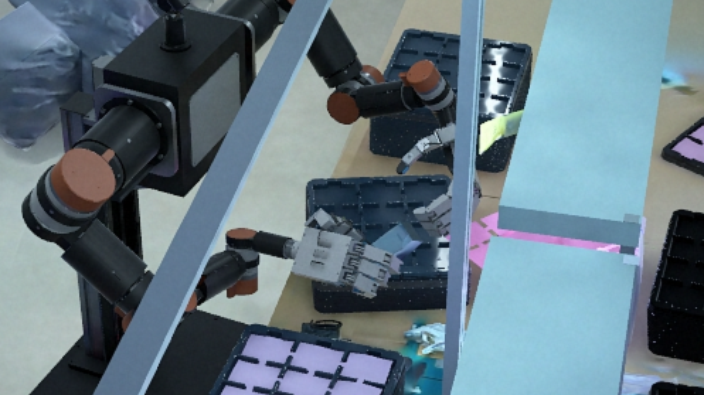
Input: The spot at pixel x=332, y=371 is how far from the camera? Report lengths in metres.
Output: 3.46 m
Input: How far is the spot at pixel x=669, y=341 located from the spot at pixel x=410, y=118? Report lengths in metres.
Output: 0.93 m
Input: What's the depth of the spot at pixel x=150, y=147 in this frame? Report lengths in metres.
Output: 3.52 m
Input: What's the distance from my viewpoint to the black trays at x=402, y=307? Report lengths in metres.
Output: 3.81 m
